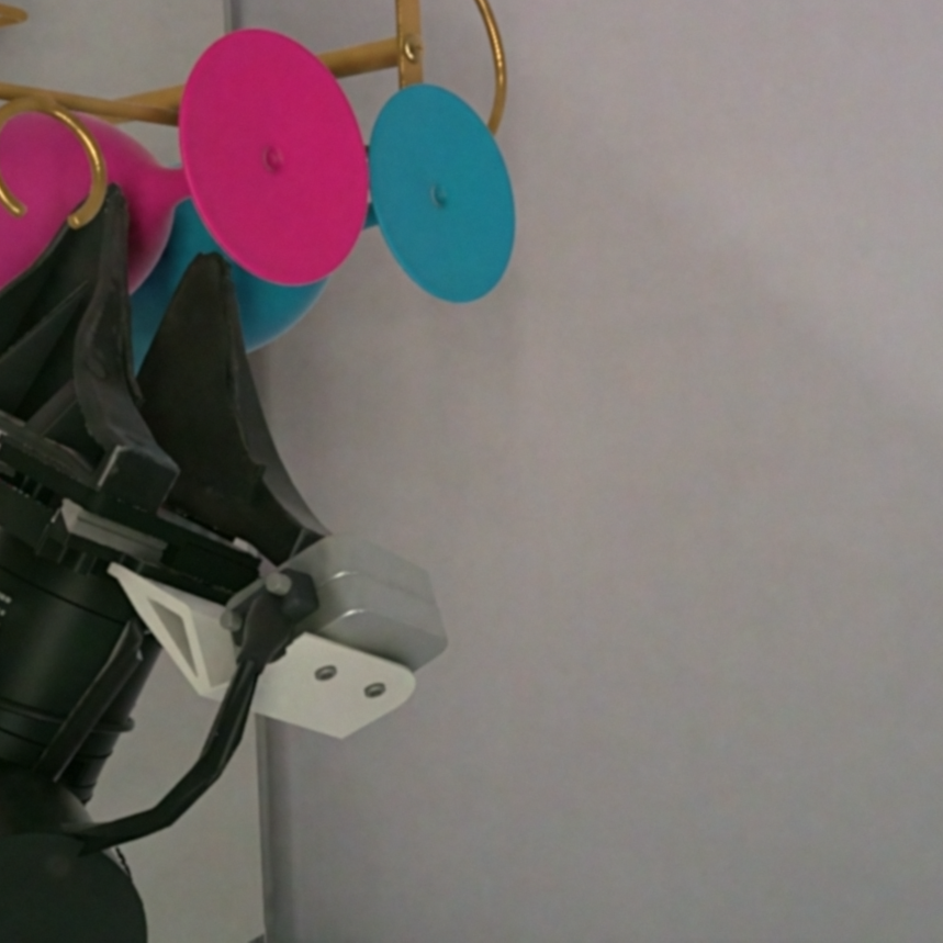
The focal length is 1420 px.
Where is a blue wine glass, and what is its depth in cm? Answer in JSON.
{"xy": [457, 259], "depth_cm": 48.7}
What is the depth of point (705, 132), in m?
0.736
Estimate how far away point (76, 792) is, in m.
0.390
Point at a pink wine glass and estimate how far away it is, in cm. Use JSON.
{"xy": [301, 153], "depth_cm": 43.1}
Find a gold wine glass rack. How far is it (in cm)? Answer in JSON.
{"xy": [410, 58], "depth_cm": 48.5}
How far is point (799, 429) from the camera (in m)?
0.718
